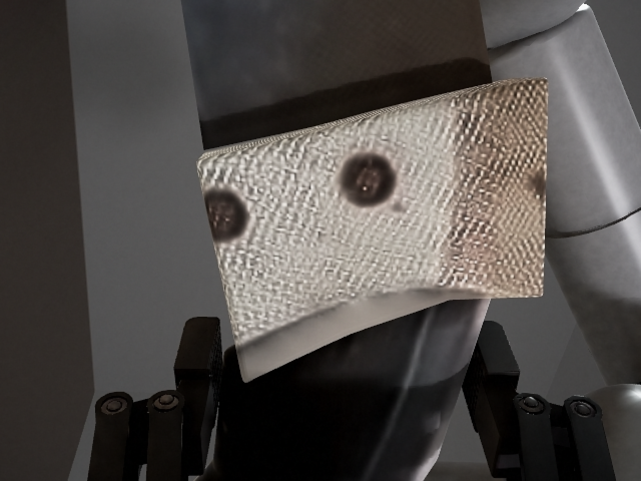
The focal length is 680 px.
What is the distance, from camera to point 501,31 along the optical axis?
396 mm

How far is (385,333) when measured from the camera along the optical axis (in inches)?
5.58

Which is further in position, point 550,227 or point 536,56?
point 550,227

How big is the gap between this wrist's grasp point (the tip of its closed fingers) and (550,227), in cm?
32.4

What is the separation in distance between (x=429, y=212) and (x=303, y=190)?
2.6cm

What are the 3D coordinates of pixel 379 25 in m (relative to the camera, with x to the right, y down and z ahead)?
(0.013, -0.046, 0.144)

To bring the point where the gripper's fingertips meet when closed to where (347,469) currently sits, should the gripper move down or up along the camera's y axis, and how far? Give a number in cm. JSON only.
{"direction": "down", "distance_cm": 2.2}

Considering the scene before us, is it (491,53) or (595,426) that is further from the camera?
(491,53)

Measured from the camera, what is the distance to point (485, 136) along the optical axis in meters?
0.13

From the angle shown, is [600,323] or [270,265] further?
[600,323]

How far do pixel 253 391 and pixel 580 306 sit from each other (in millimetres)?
375

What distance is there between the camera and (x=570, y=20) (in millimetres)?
395

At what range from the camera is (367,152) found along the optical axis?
0.436 feet

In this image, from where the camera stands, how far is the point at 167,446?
0.415ft

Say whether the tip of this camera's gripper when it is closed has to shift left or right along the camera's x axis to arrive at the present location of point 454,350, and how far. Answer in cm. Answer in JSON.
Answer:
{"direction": "right", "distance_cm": 2.3}

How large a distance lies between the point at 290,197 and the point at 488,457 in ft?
0.23

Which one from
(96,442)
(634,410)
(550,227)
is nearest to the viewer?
(96,442)

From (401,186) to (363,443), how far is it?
0.183ft

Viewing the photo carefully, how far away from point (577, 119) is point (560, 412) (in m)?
0.30

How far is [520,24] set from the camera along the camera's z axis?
1.267 ft

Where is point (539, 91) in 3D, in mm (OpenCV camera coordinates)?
(43, -29, 133)

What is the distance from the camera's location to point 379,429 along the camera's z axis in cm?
14.5

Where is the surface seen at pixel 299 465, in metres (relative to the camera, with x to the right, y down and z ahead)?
(-0.004, 0.048, 0.145)

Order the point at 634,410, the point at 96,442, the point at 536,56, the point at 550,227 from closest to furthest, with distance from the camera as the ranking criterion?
the point at 96,442 → the point at 634,410 → the point at 536,56 → the point at 550,227

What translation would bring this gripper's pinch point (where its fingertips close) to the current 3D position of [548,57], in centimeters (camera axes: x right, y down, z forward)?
(12.8, -13.5, 23.3)

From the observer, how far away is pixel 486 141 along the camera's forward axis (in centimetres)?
13.4
